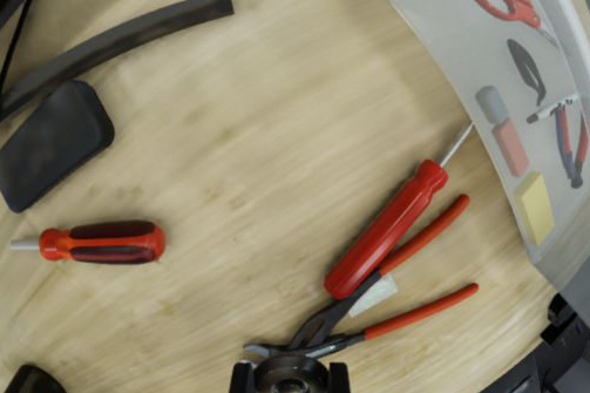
from the fingertips, is the red handled screwdriver at 123,244 under 0.2 metres away
1. Yes
2. No
Answer:
1.
nearest to the jaws — the black whiteboard eraser or the pliers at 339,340?
1. the black whiteboard eraser
2. the pliers
Answer:
2.
